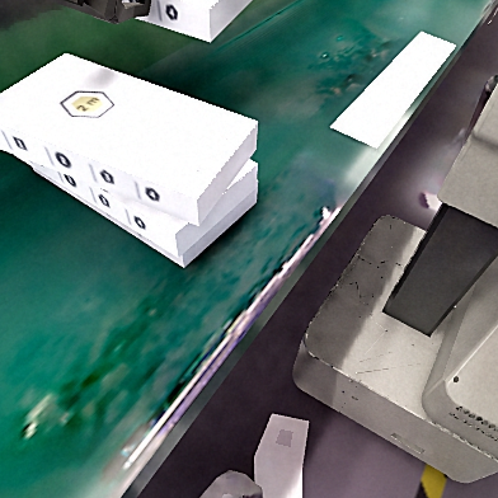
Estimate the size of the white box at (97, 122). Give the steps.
Physical size ≈ 19.6 cm
Endpoints: (9, 88), (234, 176)
Size in the image = √((234 - 9)² + (176 - 88)²) = 242 px
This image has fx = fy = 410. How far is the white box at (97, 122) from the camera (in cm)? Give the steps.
Distance from the camera = focal length · physical size / size in the image = 410 · 19.6 / 242 = 33.2 cm
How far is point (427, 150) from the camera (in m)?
1.771
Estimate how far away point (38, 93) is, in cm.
33.8
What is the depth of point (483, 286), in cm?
87.0
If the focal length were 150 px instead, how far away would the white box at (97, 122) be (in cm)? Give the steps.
Distance from the camera = focal length · physical size / size in the image = 150 · 19.6 / 242 = 12.1 cm
